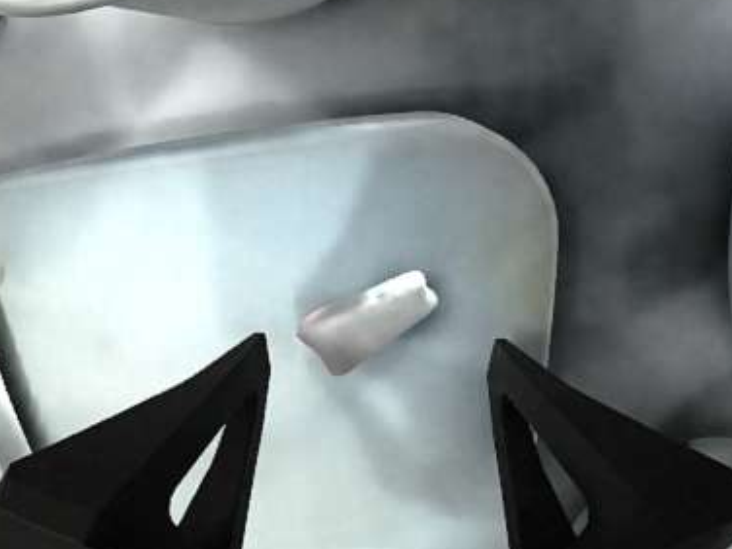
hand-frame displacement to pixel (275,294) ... 30 millimetres to the left; 9 millimetres up; 15 millimetres forward
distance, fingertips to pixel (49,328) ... 122 millimetres
